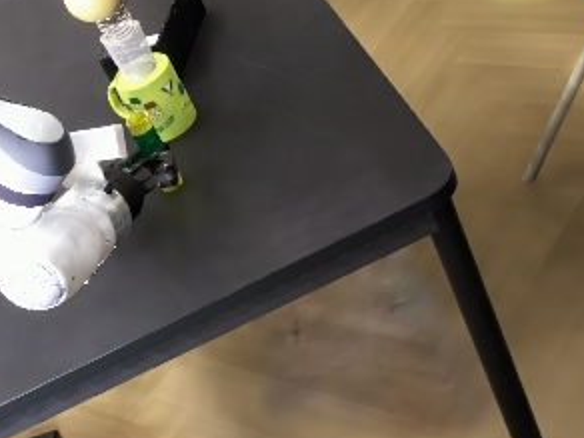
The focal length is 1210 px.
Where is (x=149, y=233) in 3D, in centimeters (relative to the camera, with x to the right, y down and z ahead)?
(-18.1, 1.8, 152.9)

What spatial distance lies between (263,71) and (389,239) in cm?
39.9

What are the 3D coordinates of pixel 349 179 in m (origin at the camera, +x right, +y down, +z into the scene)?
(0.067, -0.048, 1.466)

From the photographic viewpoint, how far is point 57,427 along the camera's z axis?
243.2 cm

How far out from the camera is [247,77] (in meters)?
1.724

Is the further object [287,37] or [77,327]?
[287,37]

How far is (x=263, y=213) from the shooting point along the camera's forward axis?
58.11 inches

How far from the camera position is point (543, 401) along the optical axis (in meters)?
2.071

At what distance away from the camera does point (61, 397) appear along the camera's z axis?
1429 mm

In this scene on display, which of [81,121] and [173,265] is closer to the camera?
[173,265]

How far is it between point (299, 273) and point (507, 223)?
110.2cm

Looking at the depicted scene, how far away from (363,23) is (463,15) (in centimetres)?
27.3

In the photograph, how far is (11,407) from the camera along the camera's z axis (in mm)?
1387

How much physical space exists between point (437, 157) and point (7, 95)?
2.732 feet

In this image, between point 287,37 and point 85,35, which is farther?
point 85,35

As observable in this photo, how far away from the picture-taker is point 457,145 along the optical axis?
8.706ft

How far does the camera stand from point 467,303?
60.05 inches
